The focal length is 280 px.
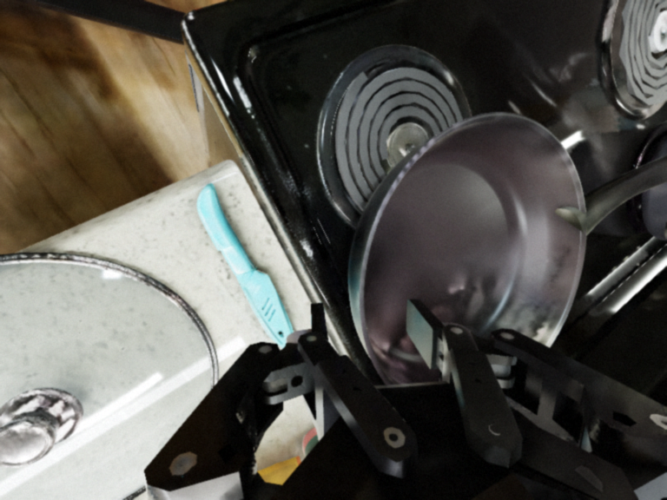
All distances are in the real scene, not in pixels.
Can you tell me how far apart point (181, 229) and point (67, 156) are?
3.073 ft

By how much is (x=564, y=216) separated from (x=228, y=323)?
378 millimetres

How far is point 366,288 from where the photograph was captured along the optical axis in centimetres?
28.1

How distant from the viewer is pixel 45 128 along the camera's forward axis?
2.740 ft

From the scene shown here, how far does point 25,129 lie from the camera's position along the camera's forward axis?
82.0cm

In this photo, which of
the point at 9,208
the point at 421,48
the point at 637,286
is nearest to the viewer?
the point at 421,48

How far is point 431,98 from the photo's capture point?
276 millimetres

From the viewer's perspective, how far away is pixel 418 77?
10.44 inches

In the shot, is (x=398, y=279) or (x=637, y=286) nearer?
(x=398, y=279)

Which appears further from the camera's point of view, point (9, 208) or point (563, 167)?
point (9, 208)

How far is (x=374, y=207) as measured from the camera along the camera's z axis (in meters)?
0.214

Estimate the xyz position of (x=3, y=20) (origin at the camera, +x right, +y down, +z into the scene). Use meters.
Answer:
(-0.890, -0.620, 0.765)

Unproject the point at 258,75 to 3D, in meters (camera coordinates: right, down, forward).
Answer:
(-0.059, -0.137, 0.222)

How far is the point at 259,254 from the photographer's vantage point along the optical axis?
29.9 centimetres

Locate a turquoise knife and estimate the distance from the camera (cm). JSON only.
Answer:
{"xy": [210, 222], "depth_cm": 26.3}

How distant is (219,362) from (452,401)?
0.916 ft

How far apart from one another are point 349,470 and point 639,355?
58.9 centimetres

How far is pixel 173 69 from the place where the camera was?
3.031 feet
